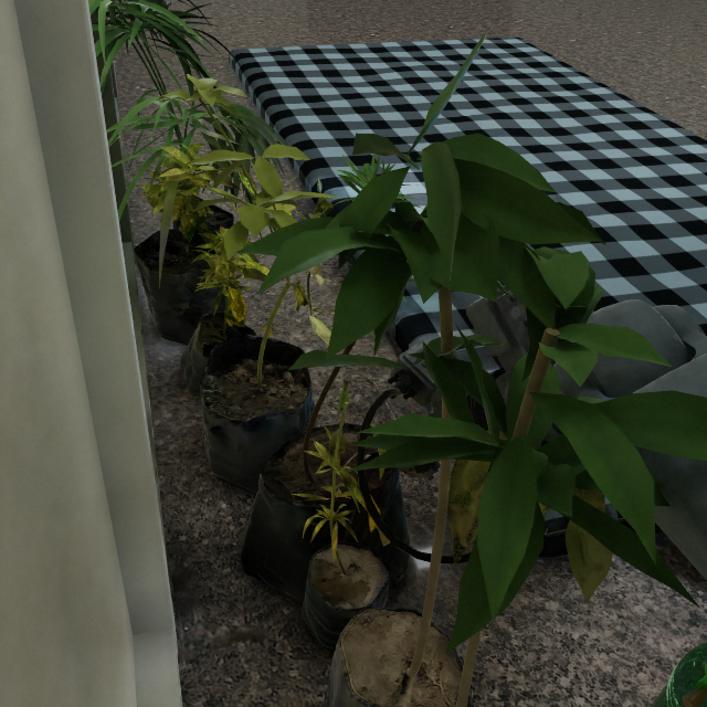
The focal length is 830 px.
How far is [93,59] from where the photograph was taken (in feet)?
1.471

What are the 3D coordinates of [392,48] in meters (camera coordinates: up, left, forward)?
(0.864, -0.111, 2.350)

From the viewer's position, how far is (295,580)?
2.567 ft

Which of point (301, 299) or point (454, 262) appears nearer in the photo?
point (454, 262)

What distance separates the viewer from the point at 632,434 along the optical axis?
1.169ft

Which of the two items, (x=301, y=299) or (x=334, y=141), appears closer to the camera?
(x=301, y=299)

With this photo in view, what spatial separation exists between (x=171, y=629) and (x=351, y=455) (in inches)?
9.06

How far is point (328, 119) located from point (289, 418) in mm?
1118

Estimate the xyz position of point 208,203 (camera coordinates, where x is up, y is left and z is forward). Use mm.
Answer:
(125, 121, 694)

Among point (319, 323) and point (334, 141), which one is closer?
point (319, 323)

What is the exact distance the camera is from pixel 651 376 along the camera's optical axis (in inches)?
19.73

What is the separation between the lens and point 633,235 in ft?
4.537

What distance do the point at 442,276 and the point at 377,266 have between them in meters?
0.044

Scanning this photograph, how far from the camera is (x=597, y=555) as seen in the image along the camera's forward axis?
0.467m

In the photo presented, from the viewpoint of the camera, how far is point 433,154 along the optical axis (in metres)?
0.374

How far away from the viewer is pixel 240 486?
91.7 centimetres

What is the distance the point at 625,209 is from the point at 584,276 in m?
1.197
